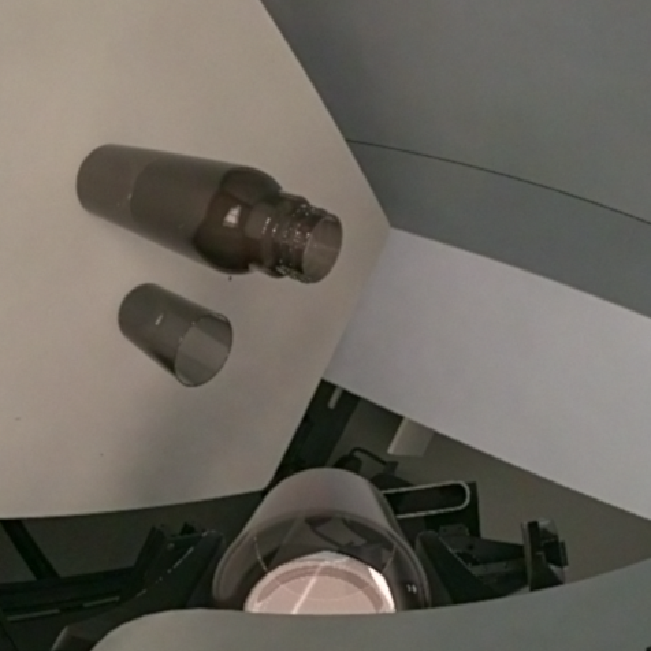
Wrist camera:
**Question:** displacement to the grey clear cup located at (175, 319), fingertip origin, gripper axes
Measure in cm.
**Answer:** left by 12.1, up by 4.2 and forward by 22.0

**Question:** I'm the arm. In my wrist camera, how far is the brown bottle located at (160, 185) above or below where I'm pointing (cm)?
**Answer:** up by 13.9

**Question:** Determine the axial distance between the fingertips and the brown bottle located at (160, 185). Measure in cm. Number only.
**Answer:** 13.0

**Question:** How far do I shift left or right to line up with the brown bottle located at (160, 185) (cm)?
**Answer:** left by 9.6

